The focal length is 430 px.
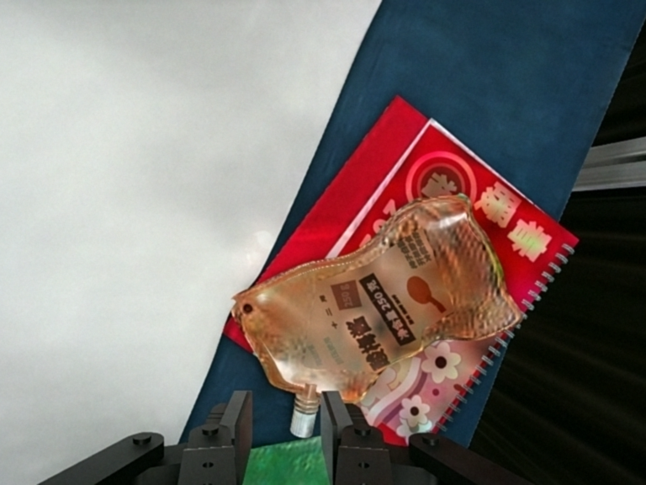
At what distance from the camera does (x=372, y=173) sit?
31.0 centimetres

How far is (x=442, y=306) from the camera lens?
1.006ft

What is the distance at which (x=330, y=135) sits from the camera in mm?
311

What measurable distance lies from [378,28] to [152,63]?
0.16 meters

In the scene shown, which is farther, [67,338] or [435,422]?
[435,422]

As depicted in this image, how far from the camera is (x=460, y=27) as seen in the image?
1.062ft

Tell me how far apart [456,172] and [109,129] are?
0.24 m

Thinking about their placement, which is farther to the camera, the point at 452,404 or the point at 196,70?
the point at 452,404

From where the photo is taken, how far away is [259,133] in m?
0.29

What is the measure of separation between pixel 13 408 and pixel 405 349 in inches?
10.63

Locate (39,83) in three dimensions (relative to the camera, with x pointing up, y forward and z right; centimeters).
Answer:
(10.4, 26.8, -18.6)

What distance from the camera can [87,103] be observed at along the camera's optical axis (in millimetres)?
274

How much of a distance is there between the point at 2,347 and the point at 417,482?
0.926 feet

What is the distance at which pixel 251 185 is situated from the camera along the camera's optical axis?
0.30 m

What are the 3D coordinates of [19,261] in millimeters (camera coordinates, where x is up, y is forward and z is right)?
(-13, 269, -201)

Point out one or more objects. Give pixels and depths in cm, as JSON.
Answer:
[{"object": "red desk calendar", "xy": [535, 245], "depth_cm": 32.8}, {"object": "orange drink pouch", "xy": [320, 334], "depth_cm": 29.6}]

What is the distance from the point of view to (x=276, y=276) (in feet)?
0.97
